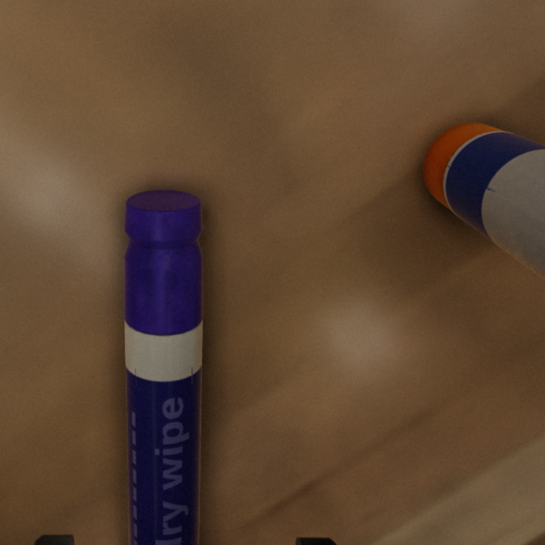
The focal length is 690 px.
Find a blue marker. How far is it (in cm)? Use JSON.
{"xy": [167, 358], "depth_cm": 14.3}
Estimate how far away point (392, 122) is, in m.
0.15
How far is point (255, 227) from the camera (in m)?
0.15
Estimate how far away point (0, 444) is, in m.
0.17
